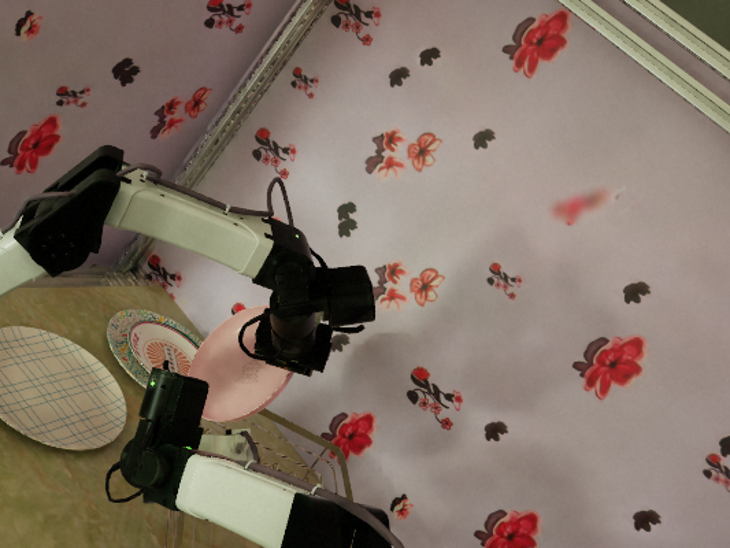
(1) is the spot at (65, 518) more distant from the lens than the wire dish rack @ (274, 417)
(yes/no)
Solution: no
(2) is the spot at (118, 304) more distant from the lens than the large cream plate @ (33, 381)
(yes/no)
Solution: yes
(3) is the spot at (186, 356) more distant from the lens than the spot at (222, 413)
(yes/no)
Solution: yes
